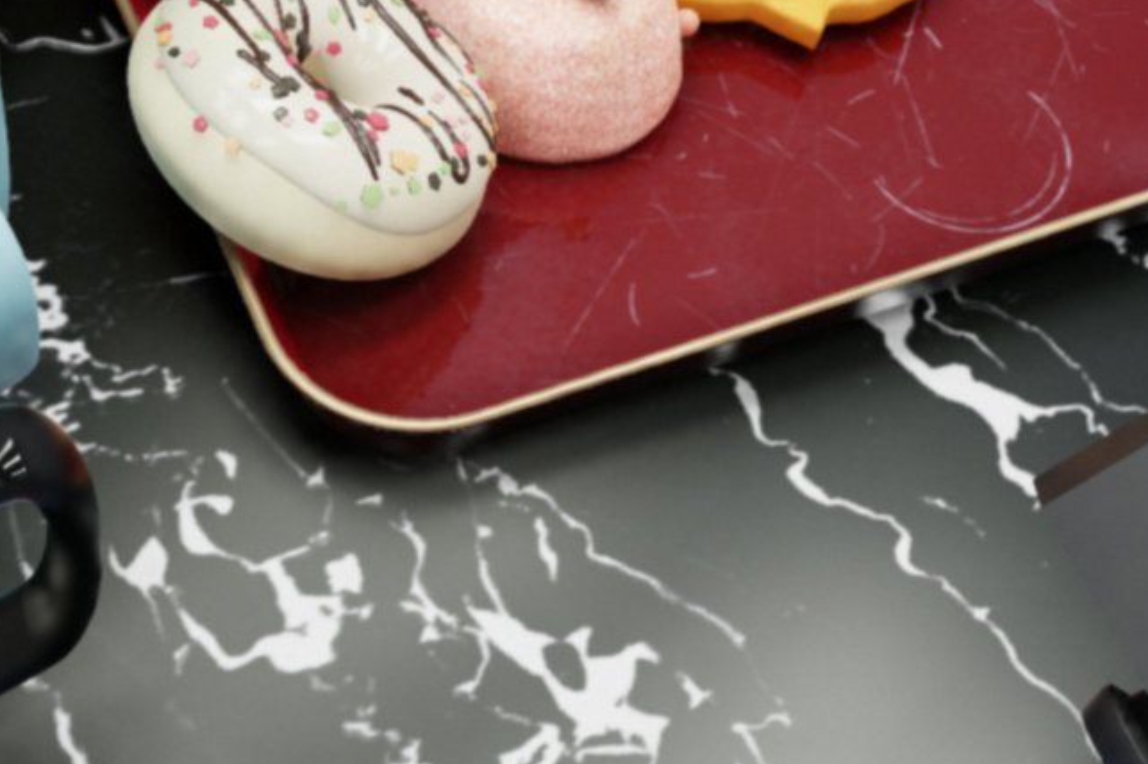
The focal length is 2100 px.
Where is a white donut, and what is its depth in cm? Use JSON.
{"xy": [281, 61], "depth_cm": 36.4}
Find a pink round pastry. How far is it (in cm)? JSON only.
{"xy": [518, 6], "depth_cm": 40.0}
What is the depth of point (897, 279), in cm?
38.6
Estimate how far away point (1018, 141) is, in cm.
43.2
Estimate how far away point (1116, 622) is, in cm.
24.5
